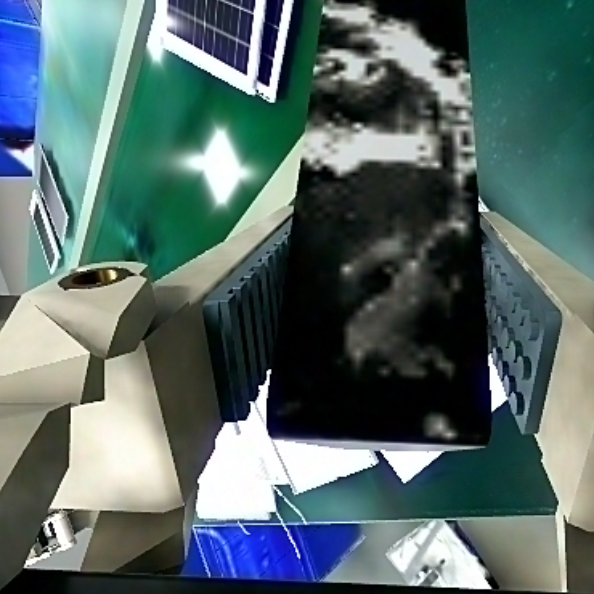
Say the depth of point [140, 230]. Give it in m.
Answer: That's 1.019 metres.
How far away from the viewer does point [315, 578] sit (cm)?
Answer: Roughly 170.2 centimetres.
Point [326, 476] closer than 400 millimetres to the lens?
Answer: No
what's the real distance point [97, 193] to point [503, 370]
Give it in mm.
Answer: Somewhere around 1230 millimetres.
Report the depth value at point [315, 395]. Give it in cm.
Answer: 6.9 centimetres, roughly.
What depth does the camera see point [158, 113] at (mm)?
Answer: Around 805 millimetres.
